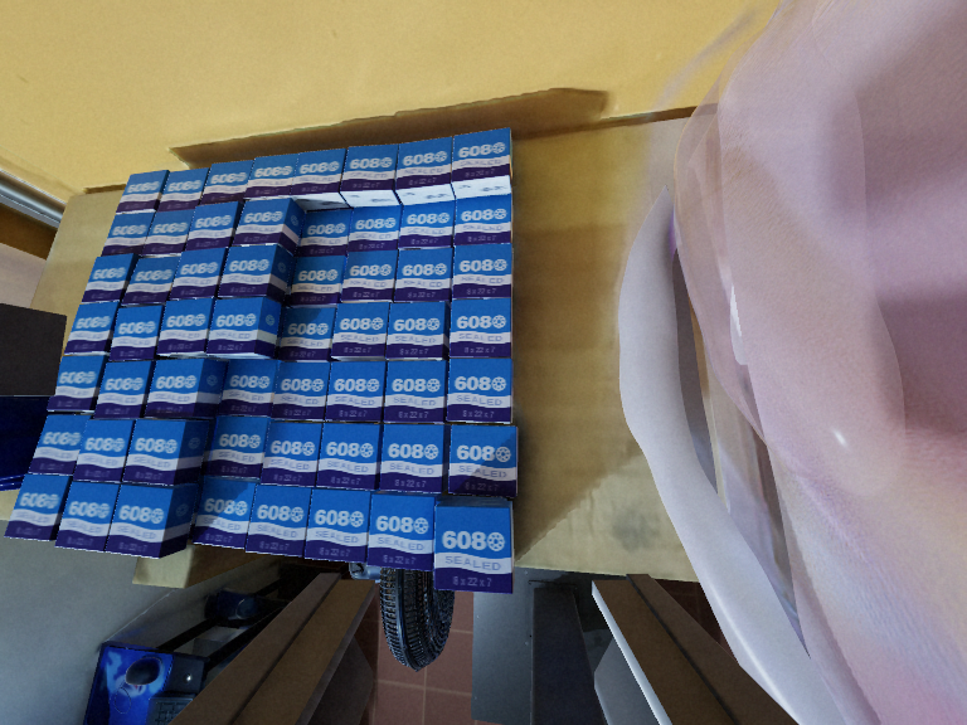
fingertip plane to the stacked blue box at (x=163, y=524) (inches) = 4.1
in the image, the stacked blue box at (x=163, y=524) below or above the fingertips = above
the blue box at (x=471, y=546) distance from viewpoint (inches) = 5.6
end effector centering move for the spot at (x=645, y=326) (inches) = 3.1 to the right, 3.1 up
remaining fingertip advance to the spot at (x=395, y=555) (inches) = 3.8
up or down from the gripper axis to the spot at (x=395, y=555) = down
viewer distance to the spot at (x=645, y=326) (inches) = 6.1
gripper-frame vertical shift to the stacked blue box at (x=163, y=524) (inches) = 1.0 down
